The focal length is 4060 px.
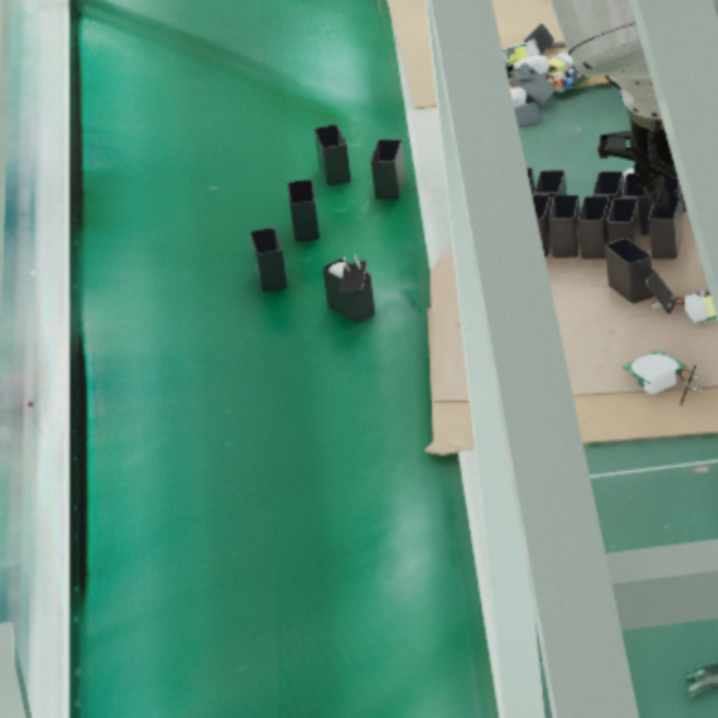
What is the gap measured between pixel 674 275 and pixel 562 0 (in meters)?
0.580

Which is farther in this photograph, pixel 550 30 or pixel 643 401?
pixel 550 30

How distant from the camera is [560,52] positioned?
4.889 metres

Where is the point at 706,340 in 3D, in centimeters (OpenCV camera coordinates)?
(36.5, -1.9, 426.3)

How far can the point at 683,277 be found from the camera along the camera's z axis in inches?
172.55

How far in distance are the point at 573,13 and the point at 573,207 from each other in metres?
0.619

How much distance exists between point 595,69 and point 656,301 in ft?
1.686

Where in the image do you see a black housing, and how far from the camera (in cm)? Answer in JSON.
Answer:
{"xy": [567, 229], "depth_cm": 442.9}

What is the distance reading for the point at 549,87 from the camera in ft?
15.669

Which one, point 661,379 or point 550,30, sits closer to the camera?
point 661,379

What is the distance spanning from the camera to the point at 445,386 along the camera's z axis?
4240 mm

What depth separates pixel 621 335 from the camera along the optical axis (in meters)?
4.292

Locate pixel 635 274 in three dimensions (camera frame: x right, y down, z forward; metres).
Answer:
(0.295, -0.091, 4.327)

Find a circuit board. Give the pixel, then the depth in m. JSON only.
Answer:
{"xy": [696, 303], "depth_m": 4.293}

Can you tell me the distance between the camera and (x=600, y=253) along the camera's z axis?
4432mm

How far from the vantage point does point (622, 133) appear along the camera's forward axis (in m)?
4.354

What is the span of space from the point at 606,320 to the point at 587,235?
138 mm

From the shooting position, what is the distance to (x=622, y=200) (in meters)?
4.448
